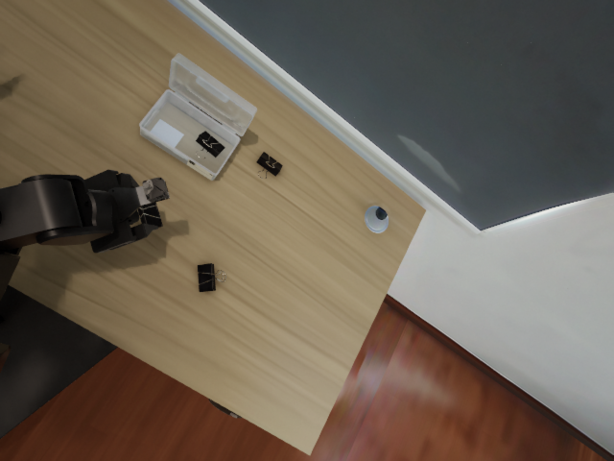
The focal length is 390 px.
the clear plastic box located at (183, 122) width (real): 165 millimetres
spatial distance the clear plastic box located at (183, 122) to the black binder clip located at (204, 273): 302 millimetres
